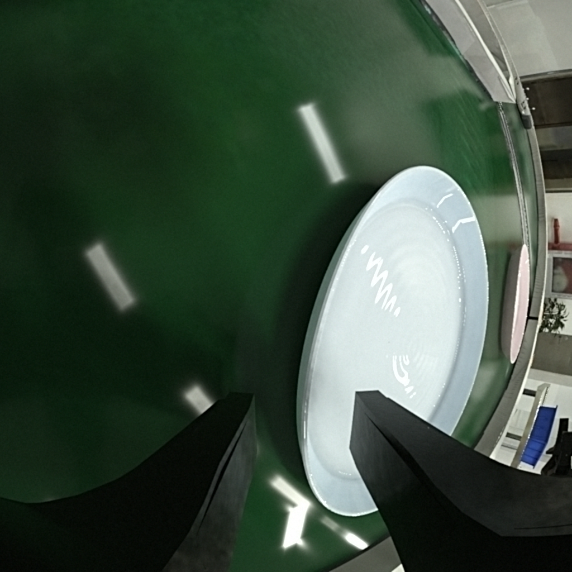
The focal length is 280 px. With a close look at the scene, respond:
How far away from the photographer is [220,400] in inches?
2.84

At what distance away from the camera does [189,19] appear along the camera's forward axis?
61 mm

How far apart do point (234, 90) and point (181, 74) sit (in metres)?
0.018

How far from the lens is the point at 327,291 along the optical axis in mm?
74

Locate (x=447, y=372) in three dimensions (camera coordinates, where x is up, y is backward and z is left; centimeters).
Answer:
(-6.4, -17.7, -11.9)

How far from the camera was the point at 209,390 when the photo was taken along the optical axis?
0.258 feet

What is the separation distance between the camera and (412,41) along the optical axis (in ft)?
0.471

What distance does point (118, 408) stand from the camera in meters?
0.063

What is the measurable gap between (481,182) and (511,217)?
0.625 feet

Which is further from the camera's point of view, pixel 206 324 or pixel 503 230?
pixel 503 230

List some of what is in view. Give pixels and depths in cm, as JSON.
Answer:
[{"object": "pale pink plate", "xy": [520, 280], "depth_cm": 36.9}]

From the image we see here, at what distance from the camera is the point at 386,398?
0.219 ft

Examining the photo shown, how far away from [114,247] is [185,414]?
5.1 centimetres

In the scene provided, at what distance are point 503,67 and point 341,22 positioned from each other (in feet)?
2.131

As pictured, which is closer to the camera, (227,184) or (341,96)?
(227,184)

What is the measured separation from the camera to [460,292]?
176 mm

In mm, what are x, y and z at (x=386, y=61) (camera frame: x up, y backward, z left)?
(132, -122, -59)

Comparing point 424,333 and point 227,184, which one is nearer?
point 227,184
